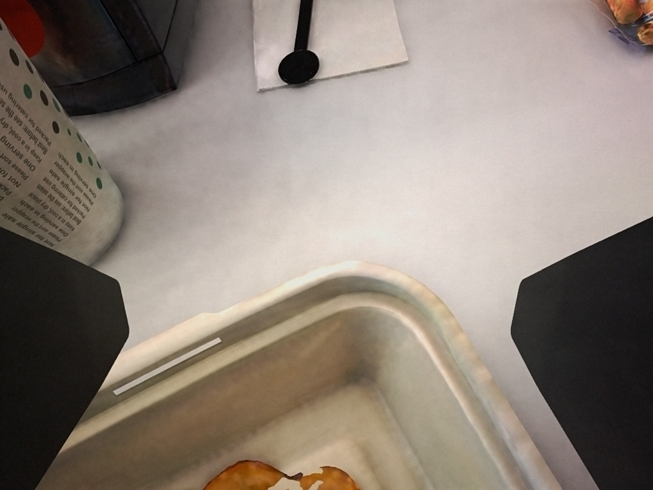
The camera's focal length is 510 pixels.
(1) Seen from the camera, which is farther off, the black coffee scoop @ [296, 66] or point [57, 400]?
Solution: The black coffee scoop @ [296, 66].
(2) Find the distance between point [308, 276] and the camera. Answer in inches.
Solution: 5.7 inches.
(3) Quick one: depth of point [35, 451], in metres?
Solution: 0.065 metres.
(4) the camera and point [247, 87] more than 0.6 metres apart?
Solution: No.
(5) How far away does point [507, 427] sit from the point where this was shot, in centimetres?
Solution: 13.0 centimetres.
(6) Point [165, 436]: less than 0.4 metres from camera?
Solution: Yes.
